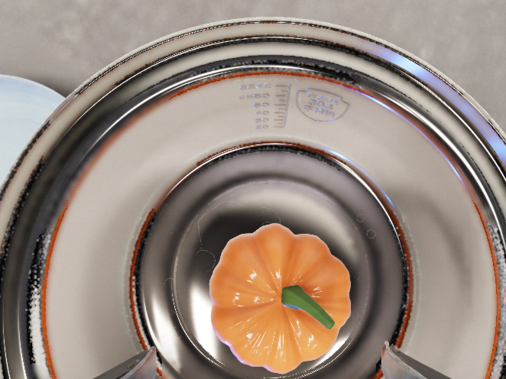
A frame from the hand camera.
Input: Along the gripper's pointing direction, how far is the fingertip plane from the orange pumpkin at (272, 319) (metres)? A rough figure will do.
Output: 0.03 metres
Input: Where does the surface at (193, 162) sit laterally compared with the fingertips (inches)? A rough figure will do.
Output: left by 2 inches
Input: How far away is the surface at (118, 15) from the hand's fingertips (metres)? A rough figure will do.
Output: 0.33 metres
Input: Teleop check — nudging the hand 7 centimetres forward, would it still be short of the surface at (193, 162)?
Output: yes
